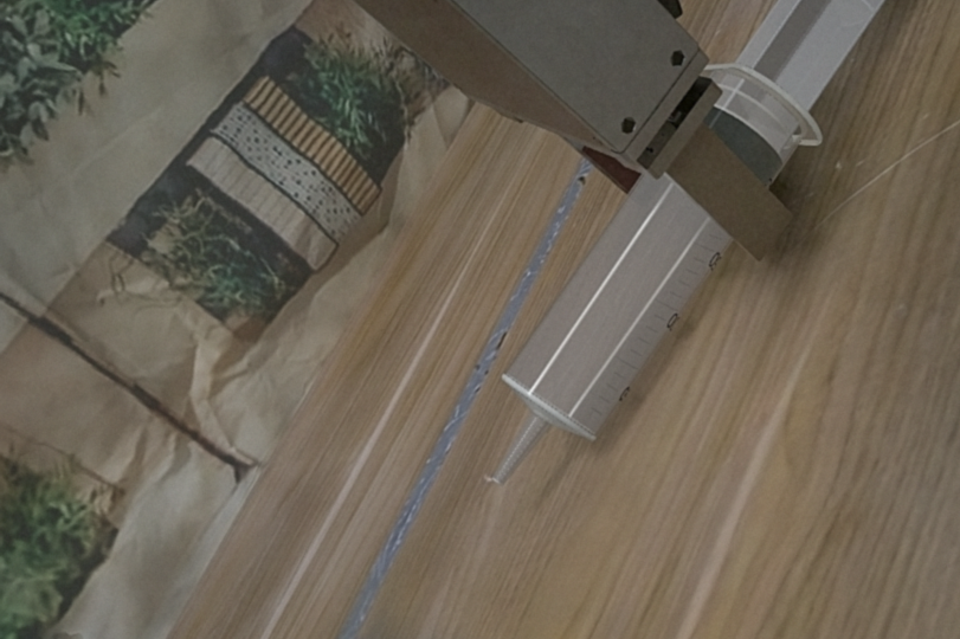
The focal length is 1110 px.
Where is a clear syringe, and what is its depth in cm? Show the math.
Position in the image: (629, 275)
Edges: (549, 307), (641, 371)
Size in pixels = sqrt((641 - 549)**2 + (371 - 307)**2) = 112 px
Actual size ~ 4.6 cm
Distance from the camera = focal length * actual size / size in pixels = 1110 * 4.6 / 112 = 45.6 cm
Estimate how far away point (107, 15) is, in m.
0.750
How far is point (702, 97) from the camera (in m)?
0.370
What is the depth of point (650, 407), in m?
0.454
